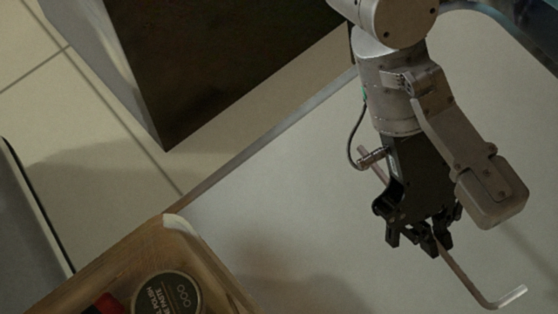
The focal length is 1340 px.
If I'm looking through this camera, how far away is the large hex key near <517, 292>, in feet? Just the number.
=> 3.7
Could you check if pixel <91, 19> is closer to the camera than 10 feet?
=> yes
please estimate depth for pixel <250, 78>
(in feet) Just the number.
=> 6.3
what is distance of pixel <391, 209> to the camera
(in feet) Just the number.
=> 3.7
I need to know if pixel <172, 81> is closer than 10 feet to the camera.
=> yes
Pixel <105, 269> or pixel <194, 45>, farther from camera?
=> pixel <194, 45>
So how far away from us is pixel <396, 129> in this picture, in feet? Just the number.
=> 3.5
I'm wondering how far pixel <396, 129> is from pixel <194, 45>. (in feet) Just the number.
=> 2.5
